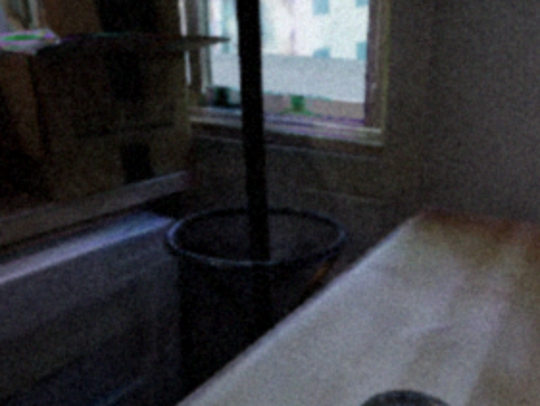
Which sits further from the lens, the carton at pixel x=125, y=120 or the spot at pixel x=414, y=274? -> the carton at pixel x=125, y=120
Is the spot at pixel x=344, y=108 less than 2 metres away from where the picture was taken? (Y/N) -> Y
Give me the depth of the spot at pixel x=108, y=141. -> 1.122 metres
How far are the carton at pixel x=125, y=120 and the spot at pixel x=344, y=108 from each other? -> 0.447 metres
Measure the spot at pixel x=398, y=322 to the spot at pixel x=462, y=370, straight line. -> 0.107 metres
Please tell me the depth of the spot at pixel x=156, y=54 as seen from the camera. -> 1.190 metres
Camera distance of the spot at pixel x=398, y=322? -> 0.569 metres
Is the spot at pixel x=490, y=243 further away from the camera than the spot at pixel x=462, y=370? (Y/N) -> Y
